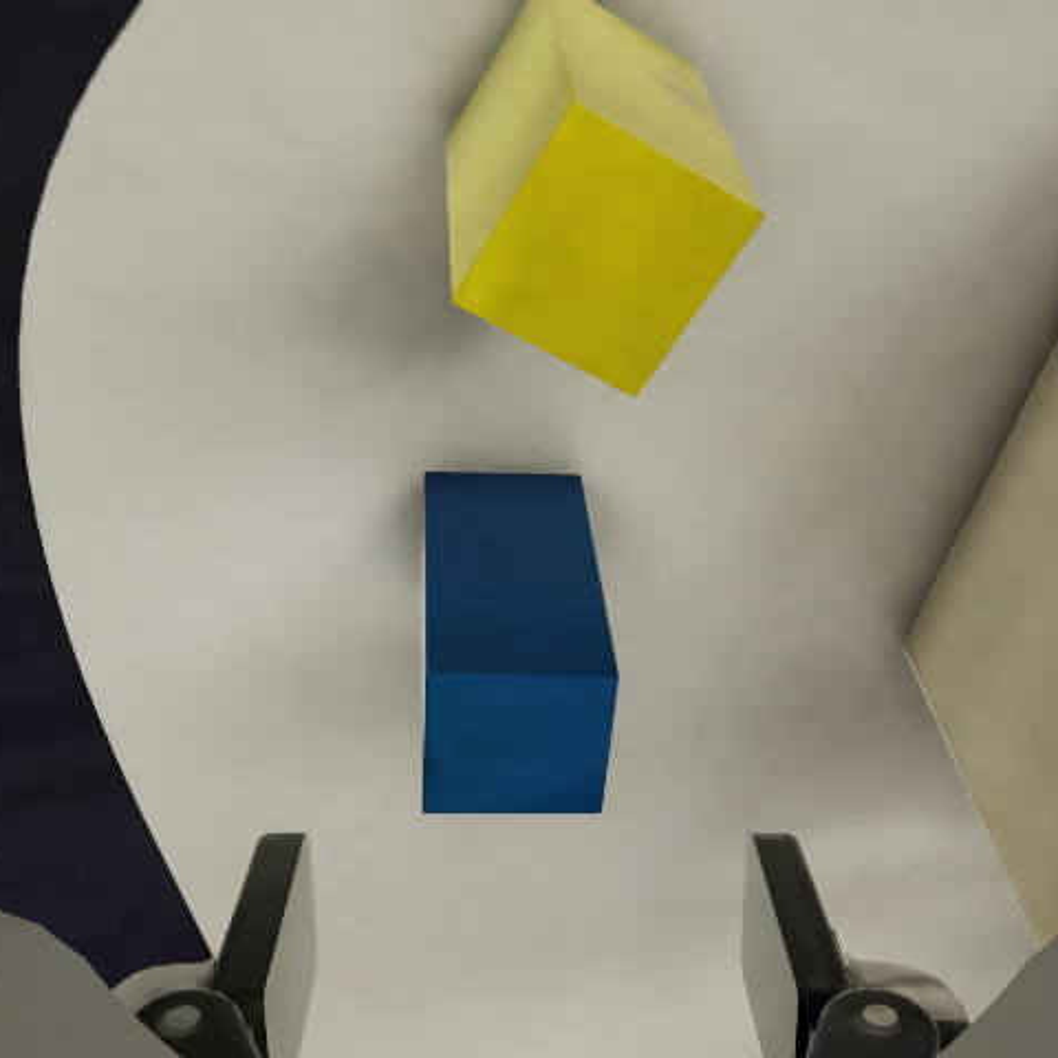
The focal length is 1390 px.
required jaw opening for the blue block at pixel (488, 613): 3.0cm
measured depth of the blue block at pixel (488, 613): 22.0cm
the yellow block at pixel (569, 263) distance to camera: 16.9cm
